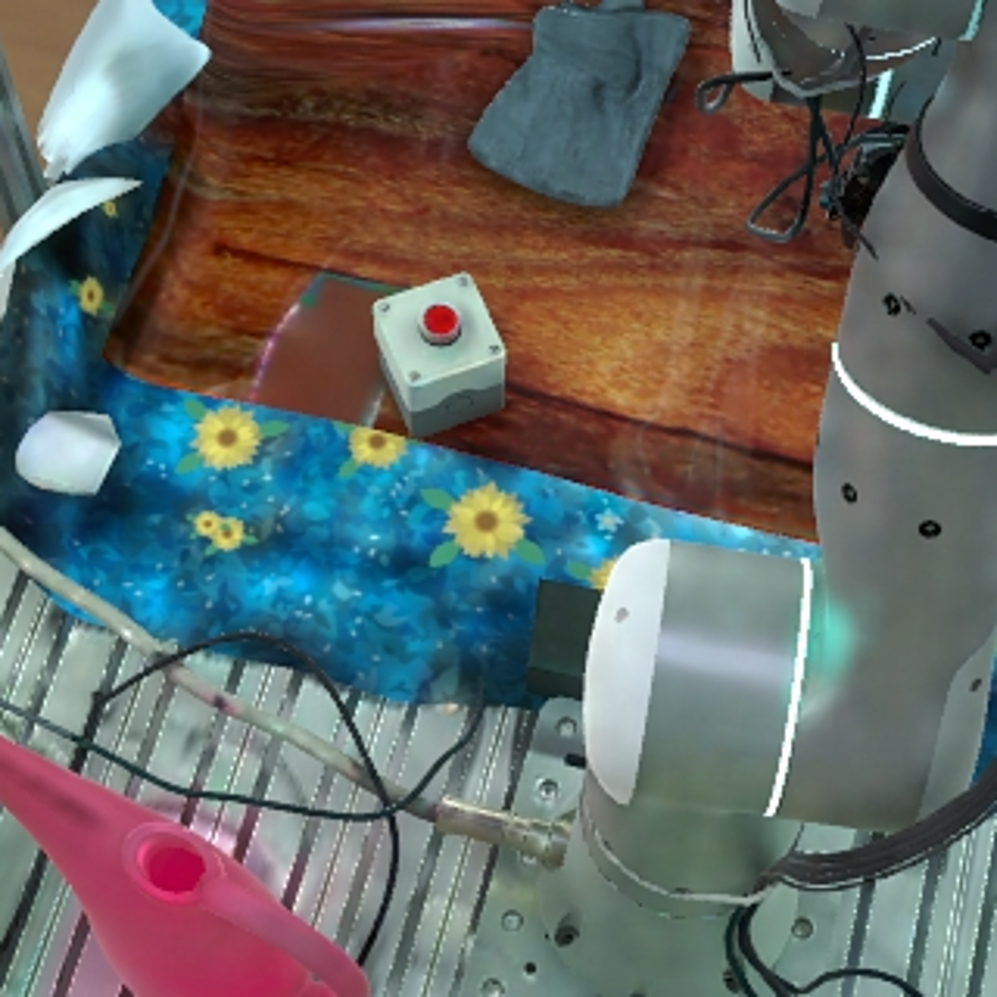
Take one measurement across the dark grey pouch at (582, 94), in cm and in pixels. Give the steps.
Real size ≈ 11.2 cm
Edges: (517, 68), (653, 122)
Apparent size = sqrt((653 - 517)^2 + (122 - 68)^2) = 146 px
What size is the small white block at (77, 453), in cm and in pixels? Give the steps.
Real size ≈ 5.9 cm
Edges: (31, 430), (108, 468)
Apparent size = sqrt((108 - 31)^2 + (468 - 430)^2) = 86 px
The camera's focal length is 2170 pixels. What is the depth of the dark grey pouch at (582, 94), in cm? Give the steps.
Distance = focal length * real size / apparent size = 2170 * 11.2 / 146 = 166.5 cm
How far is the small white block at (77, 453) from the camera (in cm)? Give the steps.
Distance = focal length * real size / apparent size = 2170 * 5.9 / 86 = 148.9 cm
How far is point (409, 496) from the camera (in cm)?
151.7
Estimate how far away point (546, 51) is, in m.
1.66
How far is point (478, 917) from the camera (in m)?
1.41
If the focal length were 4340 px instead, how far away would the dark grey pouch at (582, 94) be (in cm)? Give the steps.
Distance = focal length * real size / apparent size = 4340 * 11.2 / 146 = 332.9 cm
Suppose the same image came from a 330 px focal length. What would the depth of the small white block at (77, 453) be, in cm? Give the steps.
Distance = focal length * real size / apparent size = 330 * 5.9 / 86 = 22.6 cm
